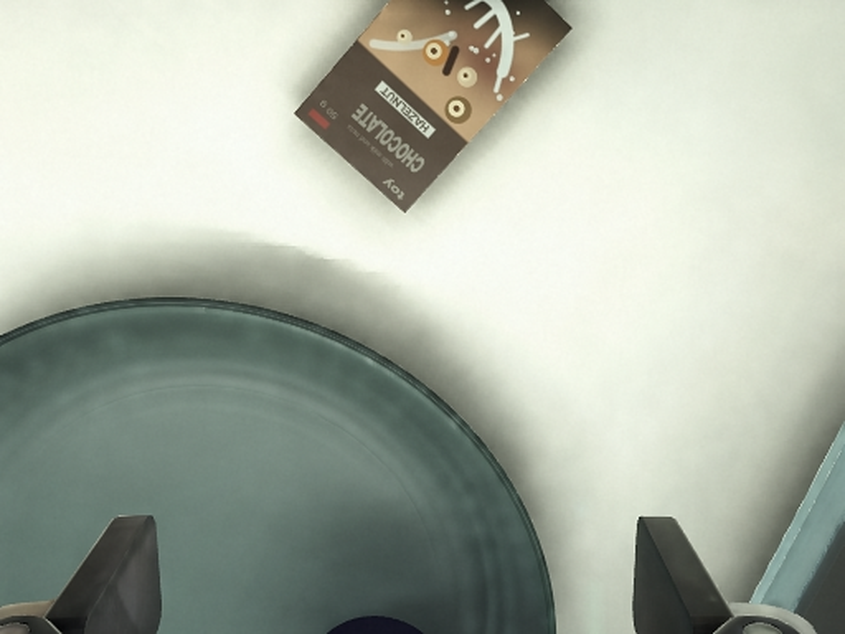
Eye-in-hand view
What horizontal-and-vertical displacement aligns the gripper with the small brown box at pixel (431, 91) (centimeters)? Reply in plain English. Depth aside, aligning with the small brown box needs a move of 0.8 cm to the right and 8.0 cm up.
What horizontal-and-vertical displacement aligns the gripper with the spot at pixel (578, 99) (centimeters)? Reply in plain English. Depth aside, aligning with the spot at pixel (578, 99) needs a move of 5.7 cm to the right and 7.7 cm up.
What horizontal-and-vertical displacement aligns the gripper with the spot at pixel (0, 591) (centimeters)? Reply in plain English. Depth aside, aligning with the spot at pixel (0, 591) needs a move of 15.4 cm to the left and 10.4 cm down.
I need the distance between the fingertips and the spot at pixel (111, 360). (in centimeters) Reply in plain English. The straight-line distance between the gripper tips and the spot at pixel (111, 360) is 18.9 cm.
